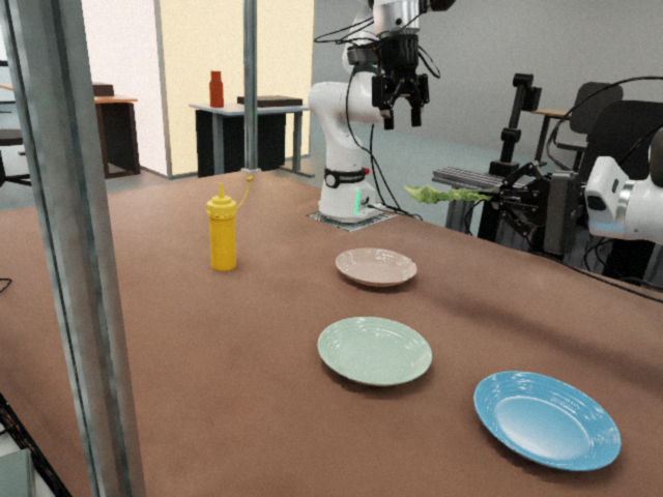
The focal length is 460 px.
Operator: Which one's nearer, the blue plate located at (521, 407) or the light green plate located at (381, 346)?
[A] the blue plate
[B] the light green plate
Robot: A
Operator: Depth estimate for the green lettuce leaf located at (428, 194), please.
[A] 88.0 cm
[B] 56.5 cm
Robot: A
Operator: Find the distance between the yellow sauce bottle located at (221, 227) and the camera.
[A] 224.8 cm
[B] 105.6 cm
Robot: B
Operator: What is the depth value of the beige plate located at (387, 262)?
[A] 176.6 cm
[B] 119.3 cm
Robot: B
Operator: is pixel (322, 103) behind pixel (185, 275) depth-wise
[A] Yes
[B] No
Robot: A
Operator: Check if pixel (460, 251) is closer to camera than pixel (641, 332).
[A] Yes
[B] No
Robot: B
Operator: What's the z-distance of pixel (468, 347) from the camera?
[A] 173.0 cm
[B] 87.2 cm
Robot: B
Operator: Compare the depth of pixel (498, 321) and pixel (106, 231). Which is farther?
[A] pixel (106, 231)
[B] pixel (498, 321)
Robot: B
